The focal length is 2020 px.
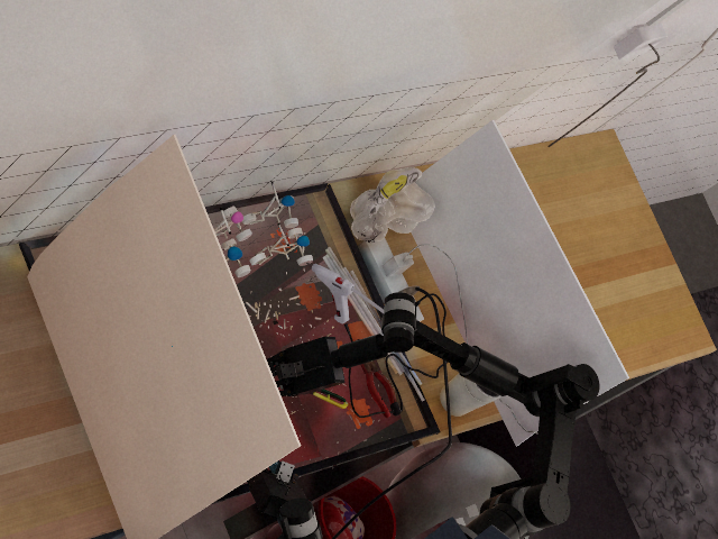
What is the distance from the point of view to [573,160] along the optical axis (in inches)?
192.78

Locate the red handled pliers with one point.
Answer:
[389,389]

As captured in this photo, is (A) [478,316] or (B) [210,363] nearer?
(B) [210,363]

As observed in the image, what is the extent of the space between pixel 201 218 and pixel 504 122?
130.9cm

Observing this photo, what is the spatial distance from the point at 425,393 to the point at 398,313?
506mm

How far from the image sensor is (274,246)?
4135 mm

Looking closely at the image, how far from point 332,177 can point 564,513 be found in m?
0.948

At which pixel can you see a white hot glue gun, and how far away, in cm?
[342,316], 423.2 cm

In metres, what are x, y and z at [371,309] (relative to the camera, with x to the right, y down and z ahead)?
(0.027, 0.085, 4.304)

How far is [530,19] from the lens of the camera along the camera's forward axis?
3.850 meters

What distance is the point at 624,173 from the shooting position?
196.14 inches

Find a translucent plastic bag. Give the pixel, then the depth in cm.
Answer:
[386, 201], 429.4 cm

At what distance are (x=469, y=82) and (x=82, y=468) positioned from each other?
1106mm

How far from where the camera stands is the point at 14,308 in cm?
382.4

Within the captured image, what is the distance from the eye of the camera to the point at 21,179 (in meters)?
3.538

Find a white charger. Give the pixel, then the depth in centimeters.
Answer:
[392, 267], 432.6 centimeters

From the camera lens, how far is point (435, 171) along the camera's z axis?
14.339 feet

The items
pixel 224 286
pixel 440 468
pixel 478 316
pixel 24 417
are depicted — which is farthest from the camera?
pixel 440 468

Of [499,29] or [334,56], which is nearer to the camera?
[334,56]

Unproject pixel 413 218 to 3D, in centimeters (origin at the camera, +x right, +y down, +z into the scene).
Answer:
(11.7, -11.0, 436.4)

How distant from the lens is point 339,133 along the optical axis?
4.074 metres
